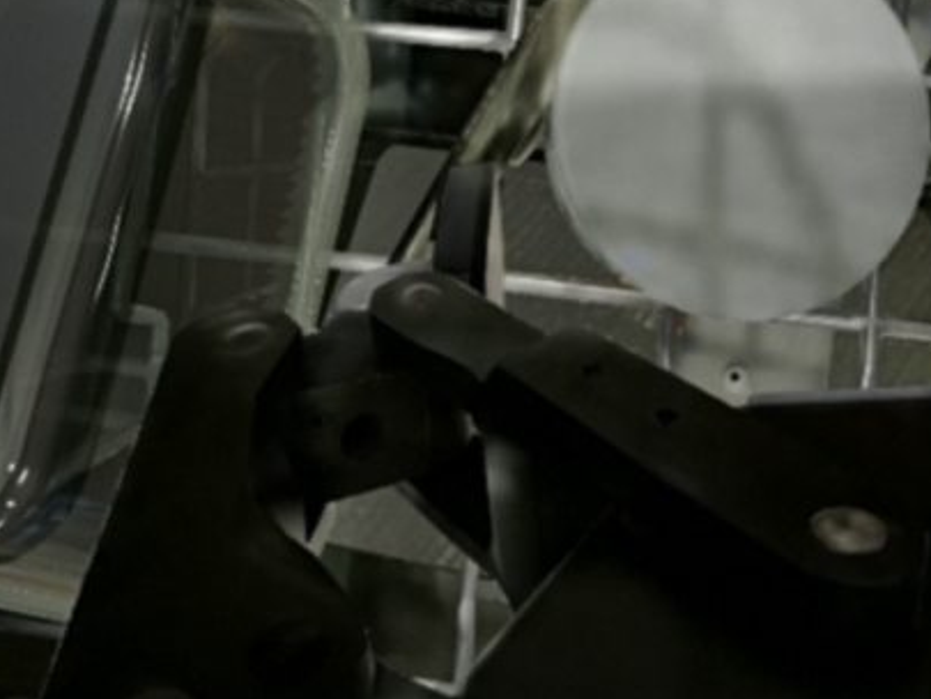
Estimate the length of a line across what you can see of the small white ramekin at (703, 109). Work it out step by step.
Real size ≈ 7.2 cm
Endpoints: (561, 53), (919, 196)
Size in the image = √((919 - 561)² + (196 - 53)²) = 386 px
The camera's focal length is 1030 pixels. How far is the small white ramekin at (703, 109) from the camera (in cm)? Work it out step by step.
Distance from the camera = focal length · real size / size in the image = 1030 · 7.2 / 386 = 19.2 cm
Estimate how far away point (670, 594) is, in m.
0.08
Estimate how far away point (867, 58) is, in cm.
19.3
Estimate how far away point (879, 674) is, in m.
0.07
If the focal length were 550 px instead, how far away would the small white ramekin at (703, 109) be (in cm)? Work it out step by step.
Distance from the camera = focal length · real size / size in the image = 550 · 7.2 / 386 = 10.3 cm
